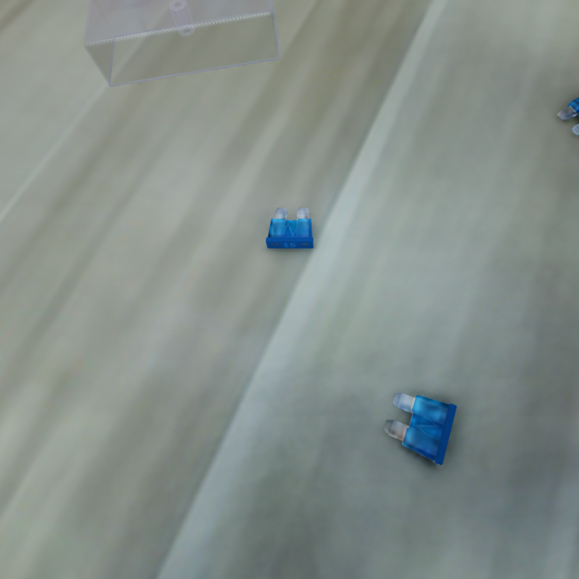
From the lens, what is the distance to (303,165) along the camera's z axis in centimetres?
15.2

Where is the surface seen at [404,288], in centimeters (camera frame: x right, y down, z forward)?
(4.4, -0.1, 12.9)

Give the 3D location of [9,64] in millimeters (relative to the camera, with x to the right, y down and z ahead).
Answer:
(-159, -128, 192)

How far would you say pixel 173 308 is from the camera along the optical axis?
0.135 meters

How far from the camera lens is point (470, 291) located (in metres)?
0.126

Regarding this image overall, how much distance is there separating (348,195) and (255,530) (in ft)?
0.418

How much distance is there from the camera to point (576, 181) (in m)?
0.137

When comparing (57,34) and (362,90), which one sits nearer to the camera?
(362,90)

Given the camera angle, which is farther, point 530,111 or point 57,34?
point 57,34

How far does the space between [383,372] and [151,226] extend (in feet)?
0.371

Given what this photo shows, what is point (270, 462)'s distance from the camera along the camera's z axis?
11.3cm

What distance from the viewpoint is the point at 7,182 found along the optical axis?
0.537 feet

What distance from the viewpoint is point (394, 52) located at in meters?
0.169

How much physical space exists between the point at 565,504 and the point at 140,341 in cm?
15.1

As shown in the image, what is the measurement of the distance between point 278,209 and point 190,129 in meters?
0.064

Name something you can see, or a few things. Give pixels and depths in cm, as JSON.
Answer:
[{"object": "blue fuse", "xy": [432, 423], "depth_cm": 10.9}]

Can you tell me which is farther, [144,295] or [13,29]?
[13,29]

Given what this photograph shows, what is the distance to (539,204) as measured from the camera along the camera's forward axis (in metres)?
0.135
